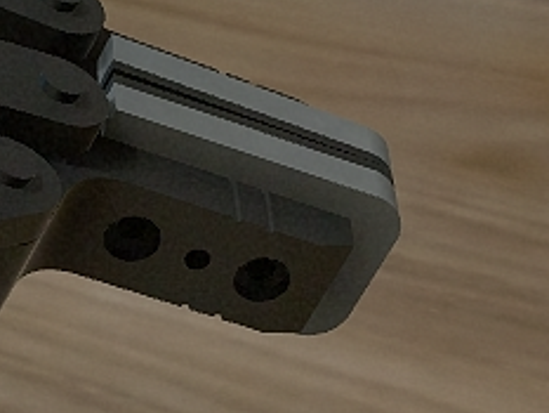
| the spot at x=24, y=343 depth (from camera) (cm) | 77.5 |
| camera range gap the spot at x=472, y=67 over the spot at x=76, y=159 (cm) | 53.1 |
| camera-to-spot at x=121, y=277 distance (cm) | 35.0 |
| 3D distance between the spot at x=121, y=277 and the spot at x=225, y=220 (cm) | 1.4 |
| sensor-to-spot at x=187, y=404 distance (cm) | 76.2 |
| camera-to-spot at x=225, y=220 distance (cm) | 34.6 |
